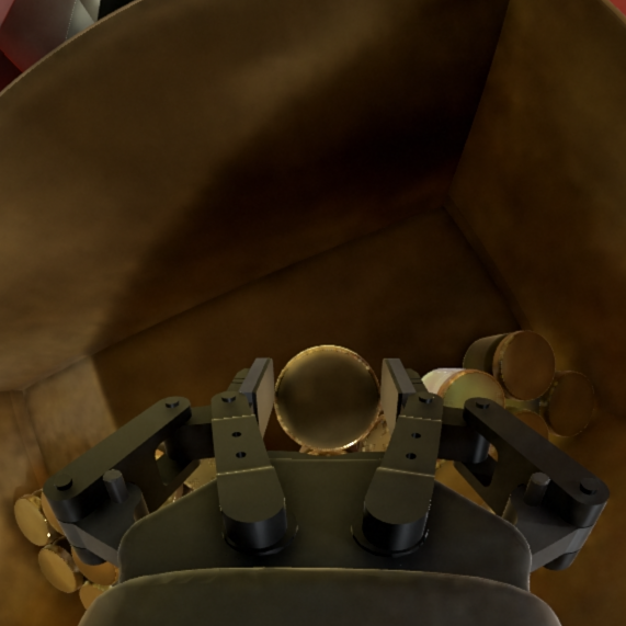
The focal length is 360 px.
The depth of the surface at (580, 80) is 105 mm.
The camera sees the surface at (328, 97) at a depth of 145 mm.
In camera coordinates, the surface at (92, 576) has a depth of 206 mm.
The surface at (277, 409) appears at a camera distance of 159 mm.
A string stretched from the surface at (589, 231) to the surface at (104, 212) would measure 257 mm.
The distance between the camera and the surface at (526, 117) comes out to 154 mm.
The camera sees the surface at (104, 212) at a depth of 148 mm.
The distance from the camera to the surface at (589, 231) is 155 mm.
